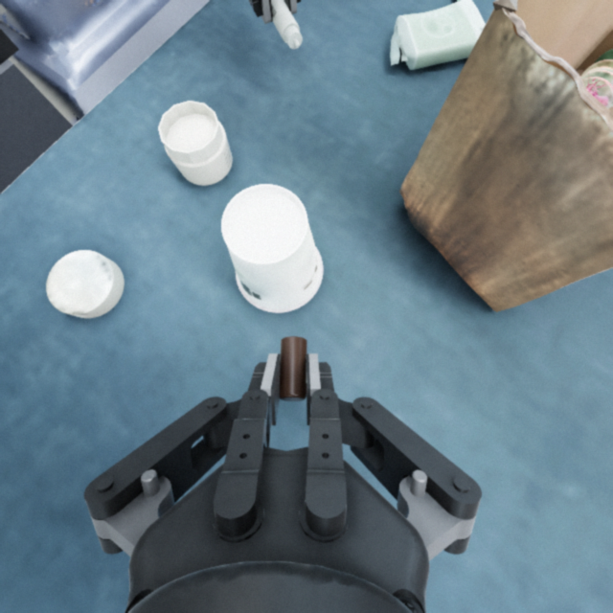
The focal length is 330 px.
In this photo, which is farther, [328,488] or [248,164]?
[248,164]

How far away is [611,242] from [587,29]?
7.83 inches

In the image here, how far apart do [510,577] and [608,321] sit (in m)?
0.205

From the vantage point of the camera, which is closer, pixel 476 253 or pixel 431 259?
pixel 476 253

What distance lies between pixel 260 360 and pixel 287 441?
64 millimetres

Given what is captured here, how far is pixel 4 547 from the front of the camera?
0.239 meters

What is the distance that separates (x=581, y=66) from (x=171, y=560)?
471 mm

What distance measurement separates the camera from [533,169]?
16.0 cm

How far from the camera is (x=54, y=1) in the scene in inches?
14.01

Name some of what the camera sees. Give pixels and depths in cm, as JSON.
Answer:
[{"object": "white cup", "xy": [261, 218], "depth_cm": 20.1}, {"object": "pack", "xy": [420, 41], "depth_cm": 29.9}]

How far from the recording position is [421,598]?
0.082 m

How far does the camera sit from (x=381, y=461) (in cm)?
14.1

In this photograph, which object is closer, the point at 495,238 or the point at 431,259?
the point at 495,238

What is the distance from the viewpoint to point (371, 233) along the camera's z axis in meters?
0.285

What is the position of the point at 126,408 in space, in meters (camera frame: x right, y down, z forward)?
(-0.140, 0.080, 0.258)

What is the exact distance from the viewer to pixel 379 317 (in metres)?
0.269

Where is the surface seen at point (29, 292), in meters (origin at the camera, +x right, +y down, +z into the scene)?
(-0.235, -0.012, 0.280)

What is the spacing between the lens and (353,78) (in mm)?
319
